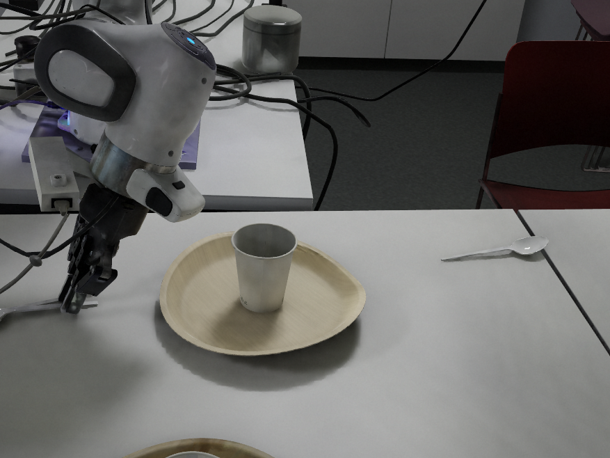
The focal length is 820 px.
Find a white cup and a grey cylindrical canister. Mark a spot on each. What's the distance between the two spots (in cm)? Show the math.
White cup: at (263, 278), depth ~ 96.2 cm
Grey cylindrical canister: at (260, 30), depth ~ 153.6 cm
Gap in the image plane ~ 43.5 cm
Depth gap = 153.6 - 96.2 = 57.4 cm
Distance = sqrt(gap in the image plane**2 + depth gap**2) = sqrt(43.5**2 + 57.4**2) = 72.0 cm
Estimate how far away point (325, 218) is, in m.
1.203
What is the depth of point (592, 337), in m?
1.019
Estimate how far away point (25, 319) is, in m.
0.960
